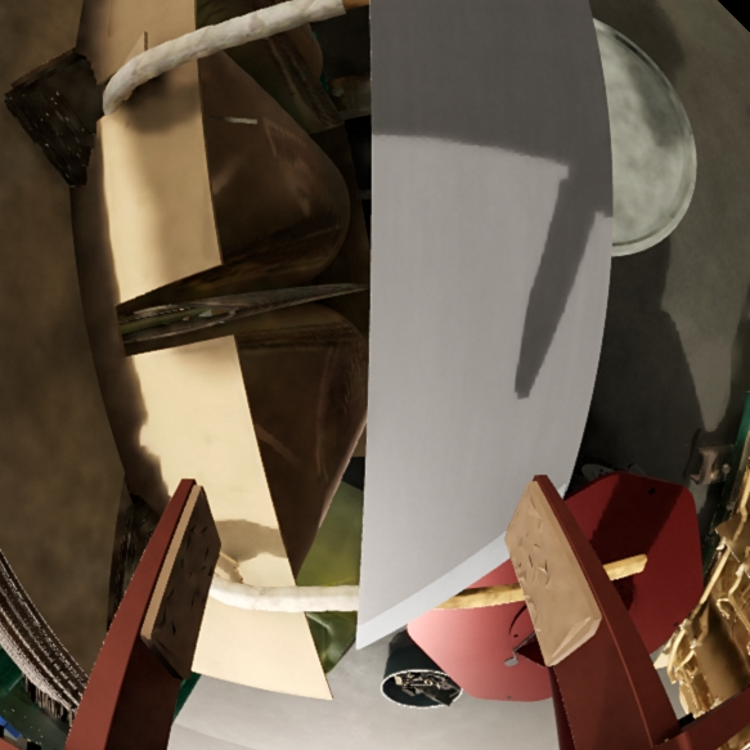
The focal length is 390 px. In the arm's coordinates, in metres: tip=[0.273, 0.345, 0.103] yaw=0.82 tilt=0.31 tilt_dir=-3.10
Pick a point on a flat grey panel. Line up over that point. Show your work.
Flat grey panel: pixel (462, 296)
Where the gripper would land: (383, 462)
Gap right in the picture ≈ 0.019 m
Gap up in the picture ≈ 0.050 m
Picture right, in the arm's axes = (cos(yaw), sin(yaw)) = (cos(0.82), sin(0.82)) = (0.682, 0.731)
Picture up, in the arm's axes = (-sin(yaw), cos(yaw)) = (-0.731, 0.682)
Move = gap right · picture right + gap up · picture up = 0.019 · (0.682, 0.731) + 0.050 · (-0.731, 0.682) = (-0.024, 0.048) m
Goal = tip + move = (0.273, 0.345) + (-0.024, 0.048) = (0.249, 0.393) m
Distance to move = √((-0.024)² + 0.048²) = 0.054 m
Lined up before moving (within 0.02 m)? 0.054 ≥ 0.02, so no
